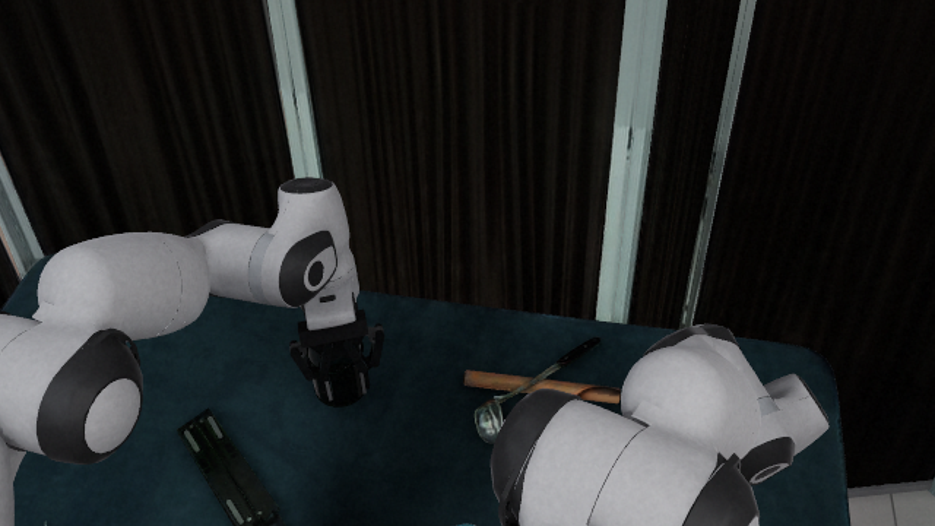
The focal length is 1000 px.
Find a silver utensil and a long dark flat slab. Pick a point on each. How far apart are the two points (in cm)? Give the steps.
Silver utensil: at (493, 415), depth ≈ 152.0 cm
Long dark flat slab: at (240, 500), depth ≈ 144.7 cm
Offset across the image ≈ 38.1 cm
Depth offset = 152.0 - 144.7 = 7.3 cm
Total distance = √(offset across the image² + depth offset²) = √(38.1² + 7.3²) = 38.8 cm
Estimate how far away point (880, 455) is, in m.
2.123
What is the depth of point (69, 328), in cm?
92.1
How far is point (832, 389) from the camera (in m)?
1.575
